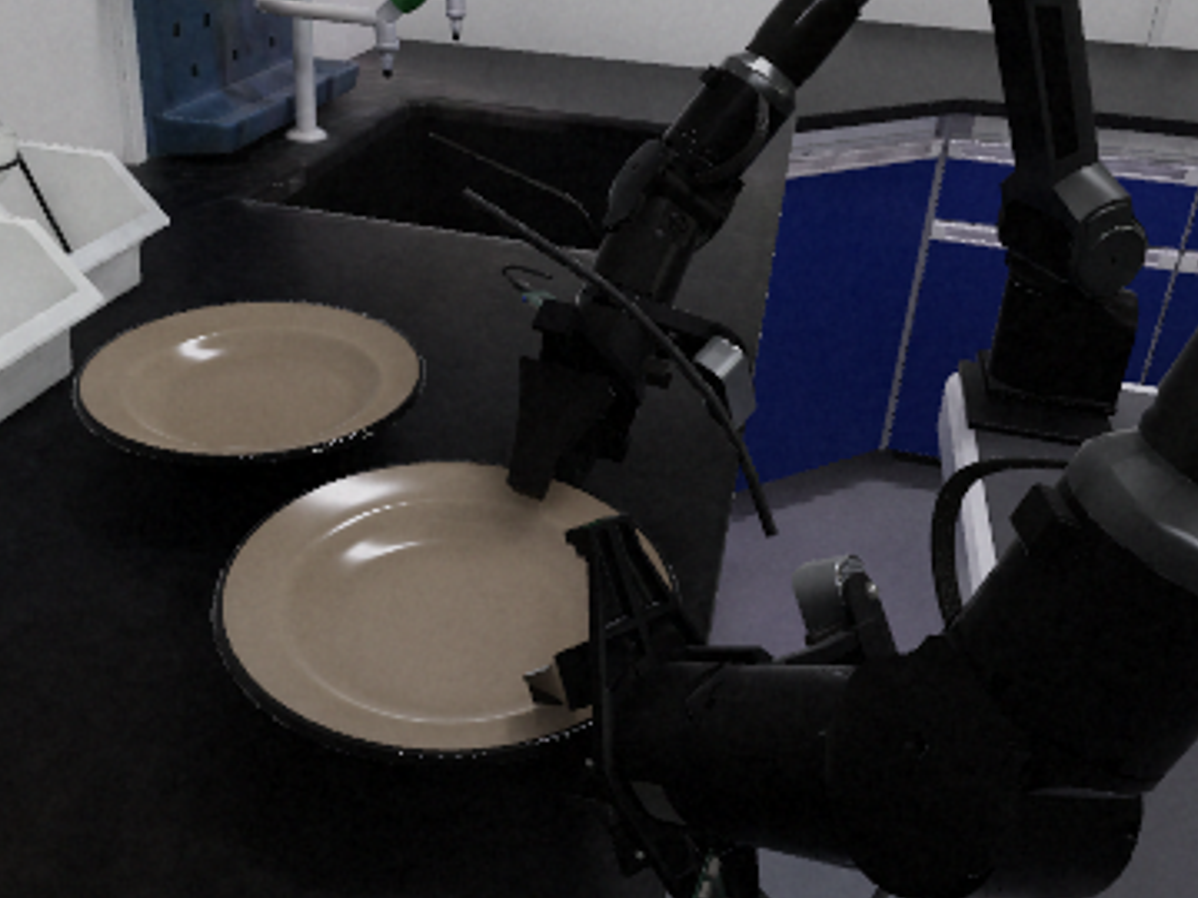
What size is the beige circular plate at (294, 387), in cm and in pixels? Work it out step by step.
Real size: about 22.0 cm
Edge pixels: (74, 392), (419, 392)
Size in pixels = 419 - 74 = 345 px
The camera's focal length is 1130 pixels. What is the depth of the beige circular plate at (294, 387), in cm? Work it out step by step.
Depth = focal length * real size / size in pixels = 1130 * 22.0 / 345 = 72.1 cm
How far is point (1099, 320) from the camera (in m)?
0.840
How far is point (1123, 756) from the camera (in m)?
0.257
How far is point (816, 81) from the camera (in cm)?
195.4
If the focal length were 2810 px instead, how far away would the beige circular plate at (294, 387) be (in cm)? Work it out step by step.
Depth = focal length * real size / size in pixels = 2810 * 22.0 / 345 = 179.2 cm
